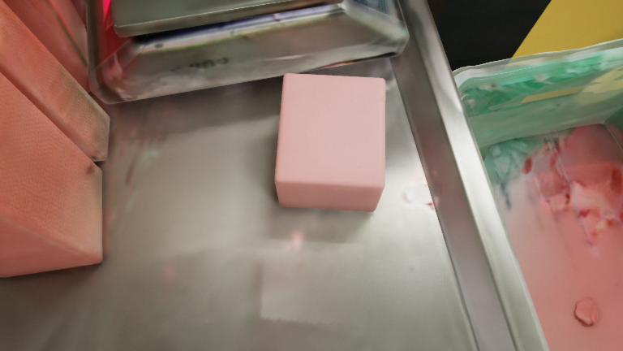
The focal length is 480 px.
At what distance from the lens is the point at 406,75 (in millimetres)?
488

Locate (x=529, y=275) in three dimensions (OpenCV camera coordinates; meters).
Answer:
(0.303, 0.138, 0.666)

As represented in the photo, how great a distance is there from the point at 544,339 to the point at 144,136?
0.401 metres

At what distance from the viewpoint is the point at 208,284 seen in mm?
422

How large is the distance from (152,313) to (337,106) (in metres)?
0.239

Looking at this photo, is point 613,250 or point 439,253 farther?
point 613,250

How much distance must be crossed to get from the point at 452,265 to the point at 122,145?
332 mm

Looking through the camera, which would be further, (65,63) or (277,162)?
(65,63)

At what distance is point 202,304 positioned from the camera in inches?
16.40

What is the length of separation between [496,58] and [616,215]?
0.292 meters

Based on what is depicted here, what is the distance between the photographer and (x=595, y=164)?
722mm

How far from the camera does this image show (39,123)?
339 mm

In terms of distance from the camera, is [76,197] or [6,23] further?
[76,197]

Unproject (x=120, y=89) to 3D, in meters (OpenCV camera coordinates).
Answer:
(-0.176, -0.079, 0.442)

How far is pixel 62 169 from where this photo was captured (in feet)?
1.203

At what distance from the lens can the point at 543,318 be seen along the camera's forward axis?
64.6 cm

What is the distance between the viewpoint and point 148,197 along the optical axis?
0.449 m
